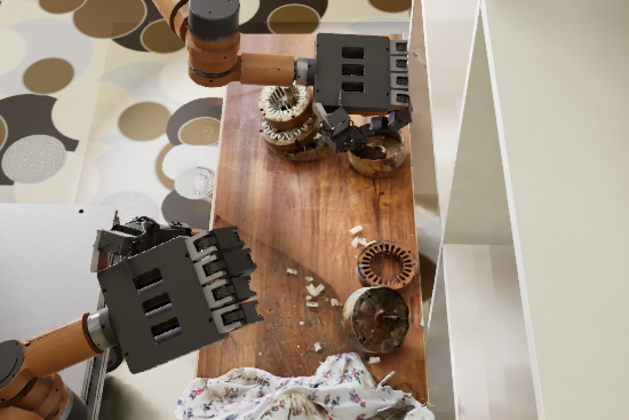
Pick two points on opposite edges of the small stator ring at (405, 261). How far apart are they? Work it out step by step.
True size ≈ 9.1 cm
Edges: (357, 259), (416, 272)
Size in the image = sqrt((416 - 357)^2 + (272 - 259)^2) = 60 px
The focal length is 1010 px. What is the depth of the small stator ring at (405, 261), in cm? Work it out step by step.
Distance from the camera = focal length * true size / size in the image = 1010 * 9.1 / 60 = 153.2 cm
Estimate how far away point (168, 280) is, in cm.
115.4
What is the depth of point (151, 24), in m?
2.699
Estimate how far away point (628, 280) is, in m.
0.792
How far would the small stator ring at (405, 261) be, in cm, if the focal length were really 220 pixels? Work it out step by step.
Distance from the camera = focal length * true size / size in the image = 220 * 9.1 / 60 = 33.4 cm
